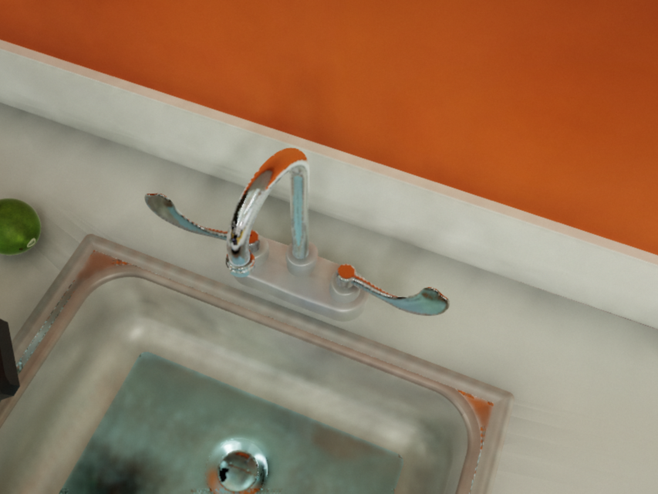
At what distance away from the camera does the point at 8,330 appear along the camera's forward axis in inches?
18.70

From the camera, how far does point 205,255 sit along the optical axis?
26.94 inches

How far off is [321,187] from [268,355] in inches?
7.92

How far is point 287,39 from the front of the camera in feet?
1.75

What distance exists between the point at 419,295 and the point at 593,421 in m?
0.22

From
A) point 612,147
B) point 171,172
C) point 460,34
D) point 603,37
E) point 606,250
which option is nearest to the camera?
point 603,37

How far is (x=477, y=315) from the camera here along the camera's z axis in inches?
25.92

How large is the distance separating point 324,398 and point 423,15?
43.2 cm

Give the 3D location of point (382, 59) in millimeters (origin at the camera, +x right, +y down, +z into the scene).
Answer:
(43, -153, 512)

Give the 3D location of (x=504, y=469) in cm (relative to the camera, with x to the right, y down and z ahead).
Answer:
(16.2, 20.6, 58.0)

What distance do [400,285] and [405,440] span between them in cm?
17.6

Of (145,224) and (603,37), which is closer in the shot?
(603,37)

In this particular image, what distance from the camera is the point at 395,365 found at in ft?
2.05

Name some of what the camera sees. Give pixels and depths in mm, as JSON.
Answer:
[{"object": "faucet spout", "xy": [297, 161], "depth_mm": 469}, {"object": "green lime", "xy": [18, 232], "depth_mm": 640}, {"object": "faucet handle", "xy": [179, 220], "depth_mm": 617}]

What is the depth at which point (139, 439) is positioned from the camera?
2.273ft

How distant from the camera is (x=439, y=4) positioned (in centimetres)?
45.0

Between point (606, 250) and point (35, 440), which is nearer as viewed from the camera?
point (606, 250)

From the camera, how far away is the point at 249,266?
47.7cm
